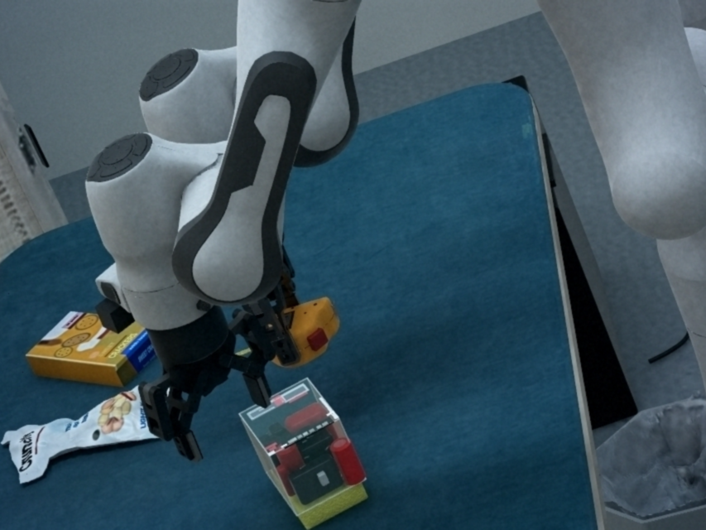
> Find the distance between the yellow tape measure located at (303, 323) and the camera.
3.32 metres
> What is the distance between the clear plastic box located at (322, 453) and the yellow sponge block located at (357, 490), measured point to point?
0.06 metres
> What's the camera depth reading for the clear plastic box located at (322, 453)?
3.20 metres
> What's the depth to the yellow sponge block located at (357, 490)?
3.23 metres
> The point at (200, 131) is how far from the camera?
3.18 metres
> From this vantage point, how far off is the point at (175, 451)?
3.45 metres
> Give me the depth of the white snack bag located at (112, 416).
3.50 metres
